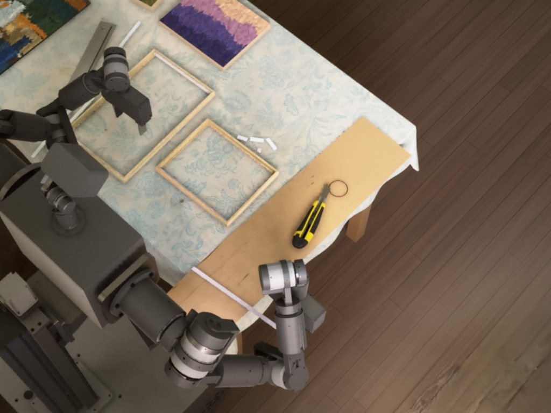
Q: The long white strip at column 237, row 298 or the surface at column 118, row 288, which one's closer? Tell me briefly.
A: The surface at column 118, row 288, it seems.
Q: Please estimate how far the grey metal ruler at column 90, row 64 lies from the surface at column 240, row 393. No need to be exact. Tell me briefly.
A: About 4 ft apart.
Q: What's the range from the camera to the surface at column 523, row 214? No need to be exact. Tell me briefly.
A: Approximately 11 ft.
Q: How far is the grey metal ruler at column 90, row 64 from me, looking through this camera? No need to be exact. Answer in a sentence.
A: That's 9 ft.
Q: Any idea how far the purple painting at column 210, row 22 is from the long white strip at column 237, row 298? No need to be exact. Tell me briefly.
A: approx 3 ft
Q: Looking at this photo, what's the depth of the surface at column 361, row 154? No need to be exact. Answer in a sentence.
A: It's 8 ft away.
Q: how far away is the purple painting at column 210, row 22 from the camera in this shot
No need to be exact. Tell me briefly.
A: 9 ft or so.
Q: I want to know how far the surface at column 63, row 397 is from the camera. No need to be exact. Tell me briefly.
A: Roughly 8 ft.
